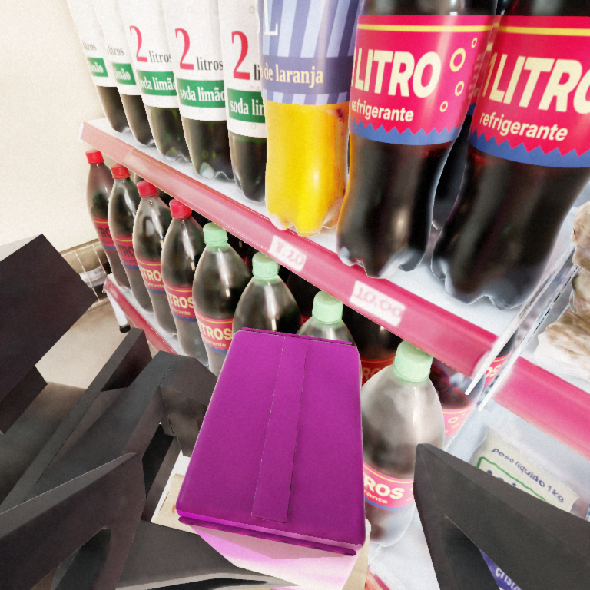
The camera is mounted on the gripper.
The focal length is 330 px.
> Depth to the purple drink pack located at (275, 418), please.
A) 0.031 m
B) 0.080 m
C) 0.050 m
B
> how far past the surface at (290, 217) is the surface at (237, 255), depth-wise
A) 0.095 m
B) 0.137 m
B
> What's the camera depth reading for the surface at (504, 210)?
A) 0.213 m
B) 0.612 m
C) 0.303 m
D) 0.431 m
A
> What's the range from the camera to the large cola bottle located at (389, 156)?
A) 0.111 m
B) 0.226 m
B
> Let me know the depth of the surface at (406, 475).
A) 0.173 m
B) 0.308 m
C) 0.547 m
B
